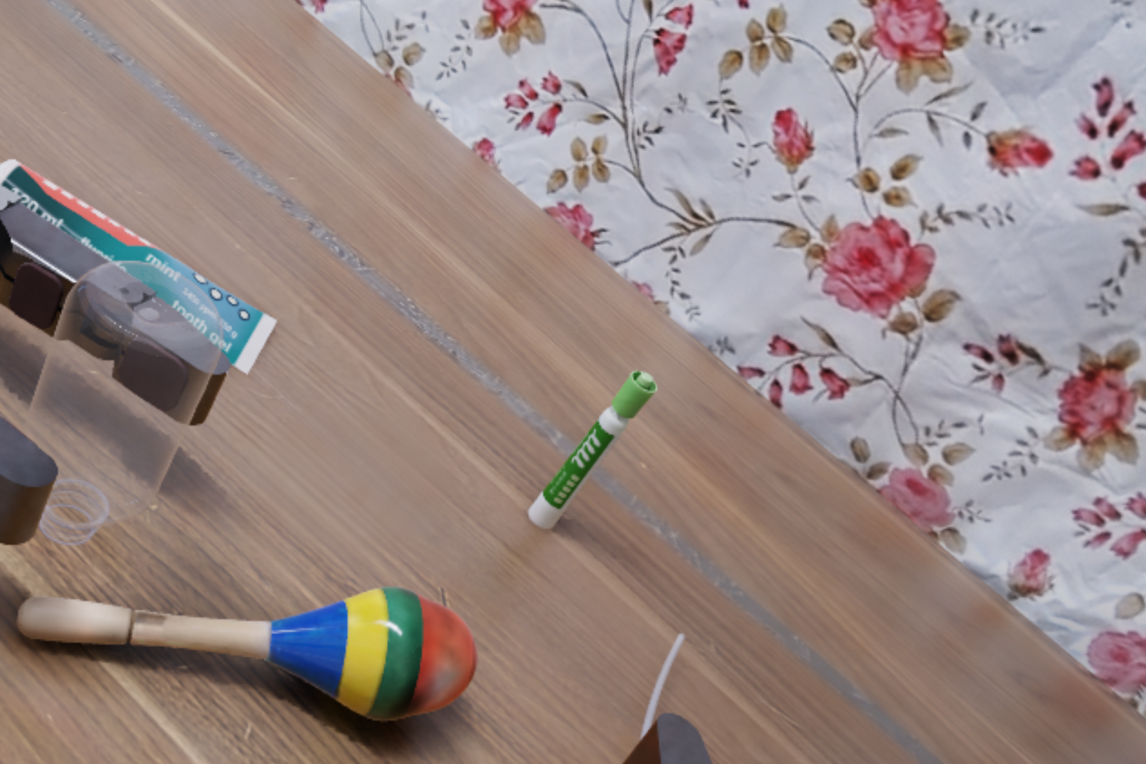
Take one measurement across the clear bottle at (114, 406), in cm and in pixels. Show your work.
Actual size: about 5.9 cm
Endpoints: (41, 373), (182, 438)
Size in pixels = sqrt((182 - 41)^2 + (438 - 373)^2) = 155 px
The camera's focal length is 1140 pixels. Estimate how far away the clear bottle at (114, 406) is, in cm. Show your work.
Distance from the camera = focal length * actual size / size in pixels = 1140 * 5.9 / 155 = 43.4 cm
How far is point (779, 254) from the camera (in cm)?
94.5
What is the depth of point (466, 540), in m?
0.65
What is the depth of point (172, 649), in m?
0.50
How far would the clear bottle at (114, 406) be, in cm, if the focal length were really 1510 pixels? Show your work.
Distance from the camera = focal length * actual size / size in pixels = 1510 * 5.9 / 155 = 57.5 cm
